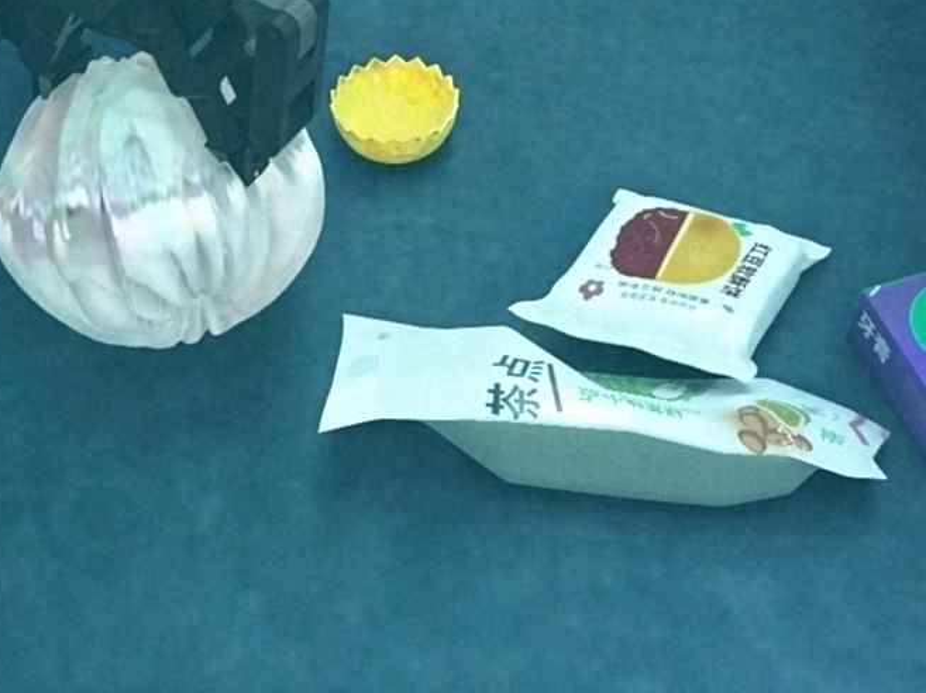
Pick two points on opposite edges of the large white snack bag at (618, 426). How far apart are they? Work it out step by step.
Physical size ≈ 18.6 cm
Opposite edges: (335, 370), (880, 478)
Size in pixels = √((880 - 335)² + (478 - 370)²) = 556 px
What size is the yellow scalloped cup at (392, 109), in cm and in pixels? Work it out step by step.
Physical size ≈ 4.7 cm
Opposite edges: (331, 109), (456, 109)
Size in pixels = 456 - 331 = 125 px
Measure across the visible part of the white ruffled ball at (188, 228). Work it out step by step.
Physical size ≈ 10.6 cm
Opposite edges: (11, 145), (294, 278)
Size in pixels = √((294 - 11)² + (278 - 145)²) = 313 px
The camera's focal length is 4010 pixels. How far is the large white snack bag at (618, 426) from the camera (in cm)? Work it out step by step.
Depth = focal length × physical size / size in pixels = 4010 × 18.6 / 556 = 134.1 cm
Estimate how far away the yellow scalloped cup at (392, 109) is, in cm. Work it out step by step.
Depth = focal length × physical size / size in pixels = 4010 × 4.7 / 125 = 150.8 cm
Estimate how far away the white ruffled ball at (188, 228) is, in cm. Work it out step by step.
Depth = focal length × physical size / size in pixels = 4010 × 10.6 / 313 = 135.8 cm
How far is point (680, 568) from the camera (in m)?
1.344
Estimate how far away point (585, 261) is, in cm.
140.8
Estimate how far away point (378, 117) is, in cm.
151.0
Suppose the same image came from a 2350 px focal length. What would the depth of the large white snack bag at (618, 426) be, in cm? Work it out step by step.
Depth = focal length × physical size / size in pixels = 2350 × 18.6 / 556 = 78.6 cm
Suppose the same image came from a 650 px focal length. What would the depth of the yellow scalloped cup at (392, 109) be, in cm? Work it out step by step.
Depth = focal length × physical size / size in pixels = 650 × 4.7 / 125 = 24.4 cm
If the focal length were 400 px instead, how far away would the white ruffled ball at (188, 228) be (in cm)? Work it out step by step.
Depth = focal length × physical size / size in pixels = 400 × 10.6 / 313 = 13.5 cm
